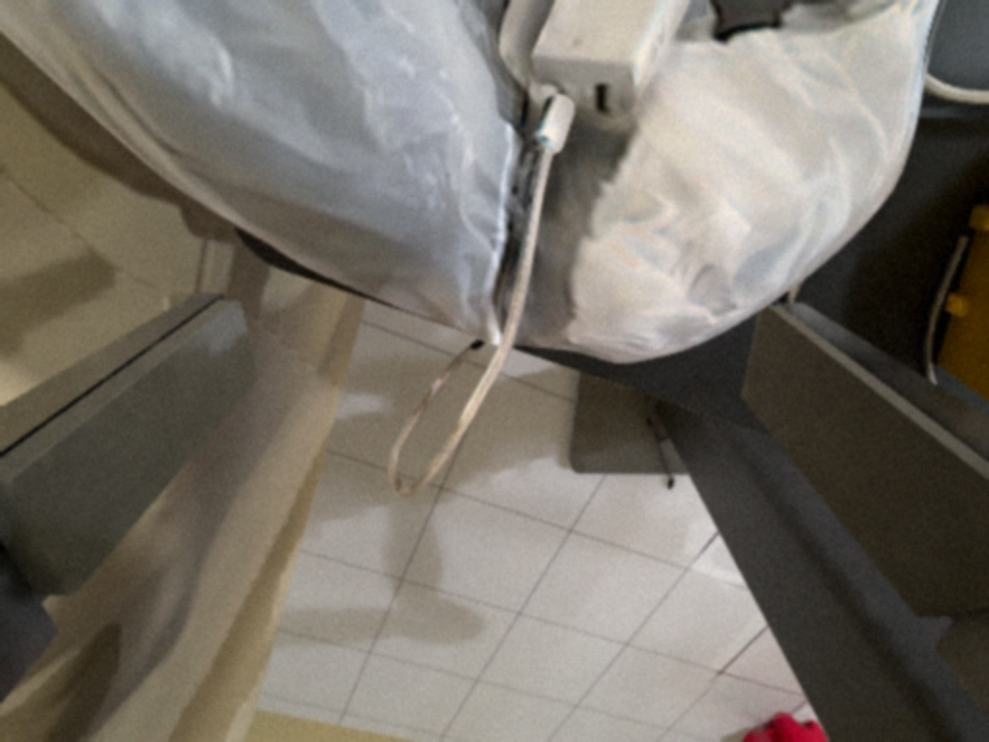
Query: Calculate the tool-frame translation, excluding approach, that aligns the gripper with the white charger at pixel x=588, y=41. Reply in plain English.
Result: Shift 2.2 cm right and 4.7 cm up.
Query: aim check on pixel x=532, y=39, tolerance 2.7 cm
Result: No.
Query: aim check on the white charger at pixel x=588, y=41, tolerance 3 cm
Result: No.
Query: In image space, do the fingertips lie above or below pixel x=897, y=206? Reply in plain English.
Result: The fingertips appear below pixel x=897, y=206 in the picture.
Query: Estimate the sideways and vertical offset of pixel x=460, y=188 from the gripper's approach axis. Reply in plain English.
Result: It's 0.9 cm left and 1.7 cm up in the gripper's frame.
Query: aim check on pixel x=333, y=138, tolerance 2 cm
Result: No.
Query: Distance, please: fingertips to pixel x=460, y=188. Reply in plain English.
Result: I'd put it at 5.1 cm.
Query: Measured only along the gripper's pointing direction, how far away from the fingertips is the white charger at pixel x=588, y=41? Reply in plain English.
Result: Approx. 7.8 cm.
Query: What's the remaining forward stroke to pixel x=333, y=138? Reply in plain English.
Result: 2.3 cm forward.
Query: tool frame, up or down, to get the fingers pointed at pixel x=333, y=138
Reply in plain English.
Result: In the gripper's frame, the vertical direction toward pixel x=333, y=138 is up.
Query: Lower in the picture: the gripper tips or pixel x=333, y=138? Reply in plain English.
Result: The gripper tips are lower in the picture.
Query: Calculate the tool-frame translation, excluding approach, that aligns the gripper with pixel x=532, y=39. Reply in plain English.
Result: You'd move 1.0 cm right and 5.0 cm up.
